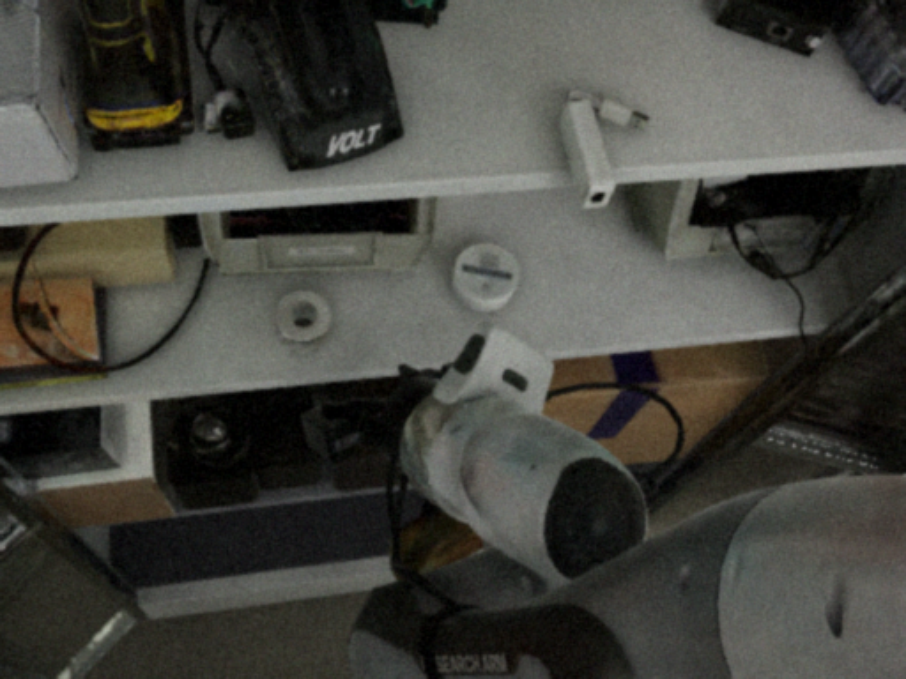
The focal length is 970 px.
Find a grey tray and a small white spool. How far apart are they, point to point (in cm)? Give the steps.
Grey tray: at (376, 250), depth ≈ 90.4 cm
Small white spool: at (287, 331), depth ≈ 89.4 cm
Gap across the image ≈ 11.1 cm
Depth gap = 90.4 - 89.4 = 1.0 cm
Distance = √(gap across the image² + depth gap²) = √(11.1² + 1.0²) = 11.1 cm
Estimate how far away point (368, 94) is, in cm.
62.2
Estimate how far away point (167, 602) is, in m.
1.654
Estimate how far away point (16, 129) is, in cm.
54.0
